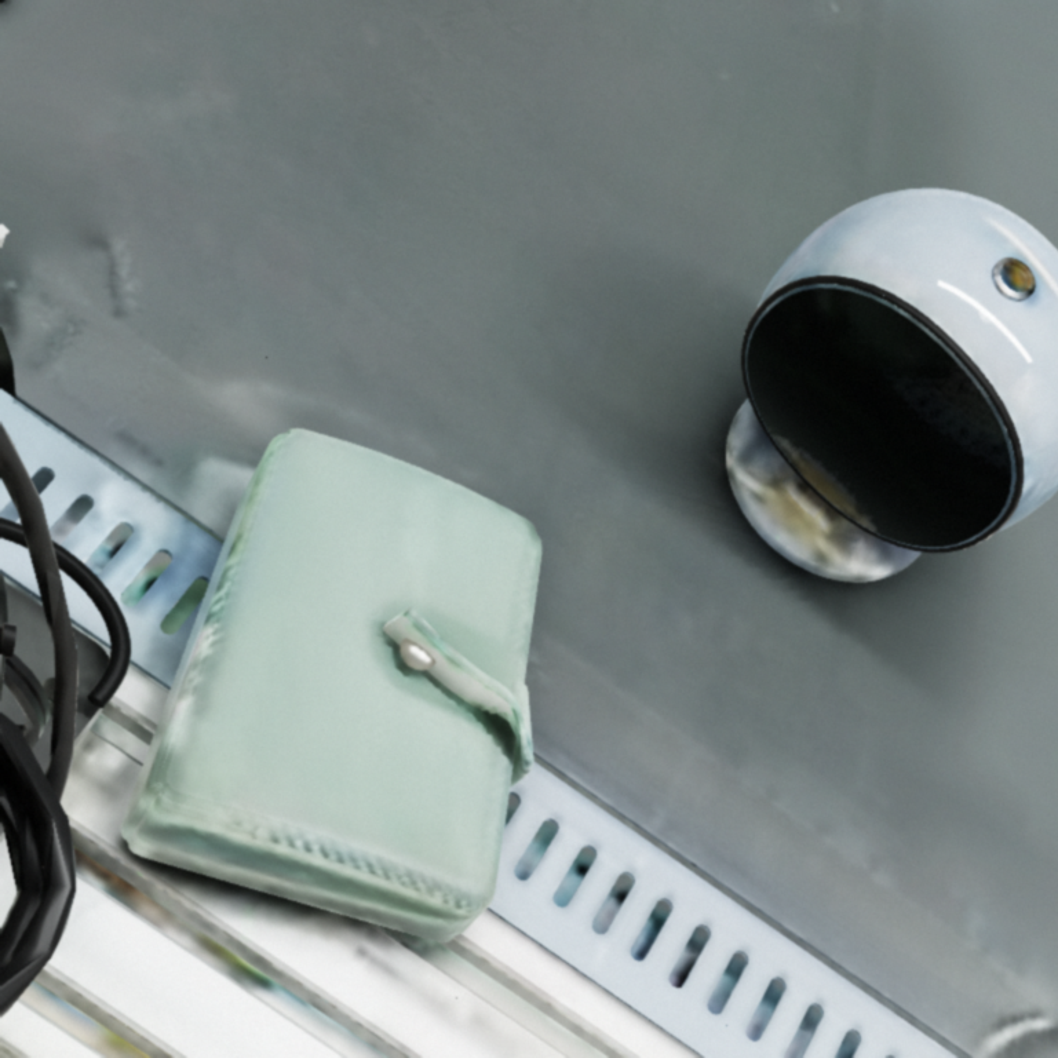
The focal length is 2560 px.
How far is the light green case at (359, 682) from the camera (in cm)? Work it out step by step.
Physical span ≈ 10.3 cm
Edge pixels: (295, 900), (423, 470)
Span in pixels = sqrt((423 - 295)^2 + (900 - 470)^2) = 449 px
Depth = focal length * physical span / span in pixels = 2560 * 10.3 / 449 = 58.7 cm
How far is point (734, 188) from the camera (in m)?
0.722
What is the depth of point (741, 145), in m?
0.731
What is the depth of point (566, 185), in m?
0.696
